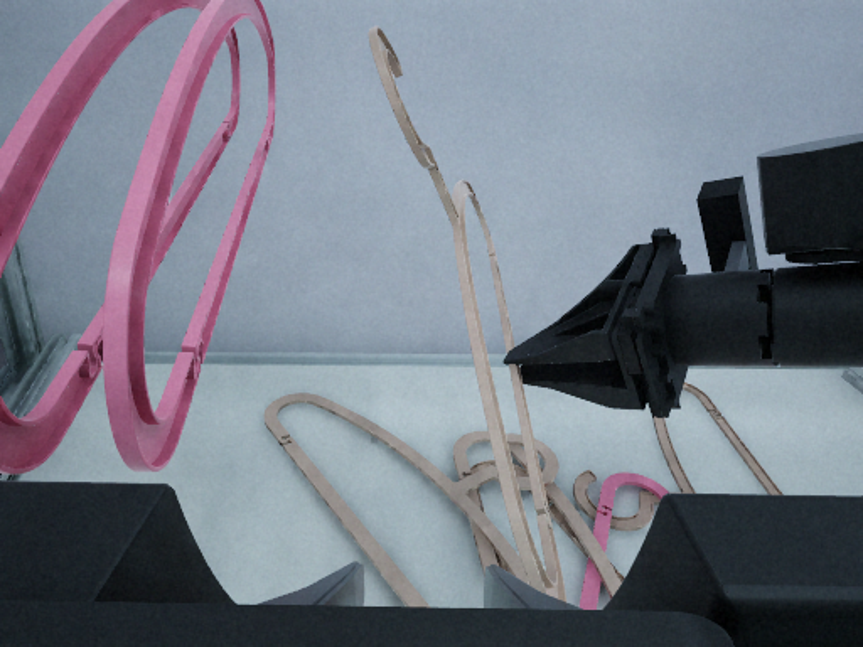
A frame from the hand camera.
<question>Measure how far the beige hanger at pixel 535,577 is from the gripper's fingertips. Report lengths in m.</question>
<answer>0.090</answer>
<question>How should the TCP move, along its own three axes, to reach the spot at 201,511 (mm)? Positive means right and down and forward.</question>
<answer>[-201, 268, 286]</answer>
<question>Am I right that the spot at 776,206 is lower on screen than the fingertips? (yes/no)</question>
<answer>no</answer>
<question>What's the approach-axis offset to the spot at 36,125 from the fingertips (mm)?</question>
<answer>55</answer>
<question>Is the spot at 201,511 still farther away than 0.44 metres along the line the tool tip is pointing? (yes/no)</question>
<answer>no</answer>
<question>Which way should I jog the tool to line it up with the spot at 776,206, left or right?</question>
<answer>right</answer>
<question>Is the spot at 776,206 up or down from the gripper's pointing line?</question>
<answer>up</answer>
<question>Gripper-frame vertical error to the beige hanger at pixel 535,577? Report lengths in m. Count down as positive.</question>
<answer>0.062</answer>
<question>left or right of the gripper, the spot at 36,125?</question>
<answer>left</answer>
